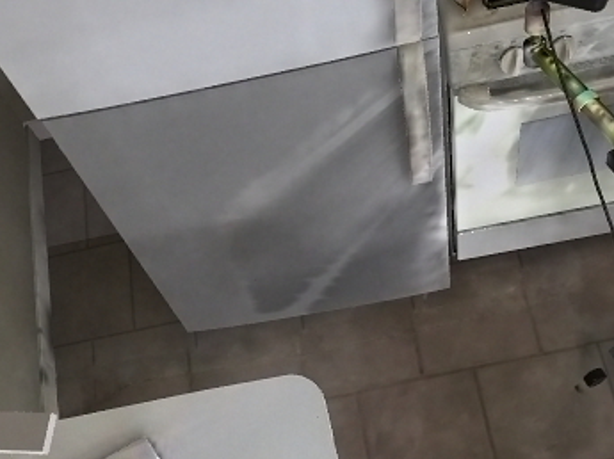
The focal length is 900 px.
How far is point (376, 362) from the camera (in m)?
2.398
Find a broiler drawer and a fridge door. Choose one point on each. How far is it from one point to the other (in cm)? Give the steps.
Broiler drawer: pixel (595, 221), depth: about 227.4 cm
Fridge door: pixel (255, 207), depth: about 190.5 cm
Difference in the image plane: about 85.5 cm
Depth difference = 227.4 - 190.5 = 36.9 cm
Distance = sqrt(difference in the image plane^2 + depth difference^2) = sqrt(85.5^2 + 36.9^2) = 93.1 cm
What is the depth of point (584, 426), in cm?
222.3
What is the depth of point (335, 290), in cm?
228.3
